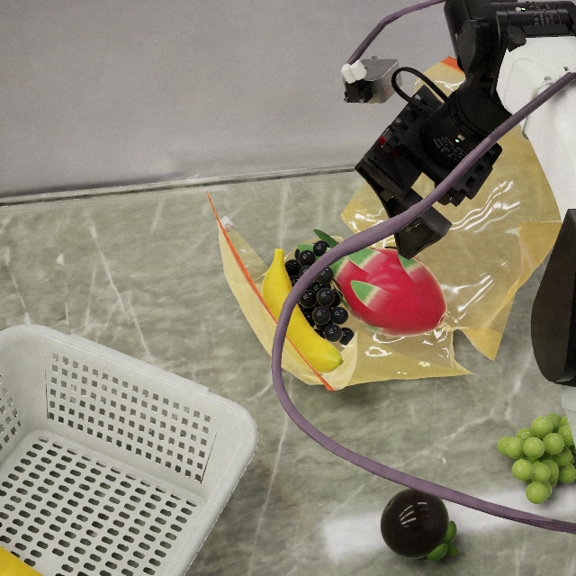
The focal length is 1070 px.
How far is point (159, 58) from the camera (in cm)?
118.4
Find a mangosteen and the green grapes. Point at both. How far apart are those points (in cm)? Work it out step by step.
Mangosteen: at (427, 520), depth ≈ 90.6 cm
Green grapes: at (535, 446), depth ≈ 96.1 cm
Gap across the image ≈ 11.8 cm
Depth gap = 96.1 - 90.6 = 5.5 cm
Total distance = sqrt(gap across the image^2 + depth gap^2) = sqrt(11.8^2 + 5.5^2) = 13.0 cm
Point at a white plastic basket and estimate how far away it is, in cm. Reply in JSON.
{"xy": [243, 433], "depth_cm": 90.2}
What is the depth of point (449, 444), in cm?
103.6
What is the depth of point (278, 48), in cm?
120.2
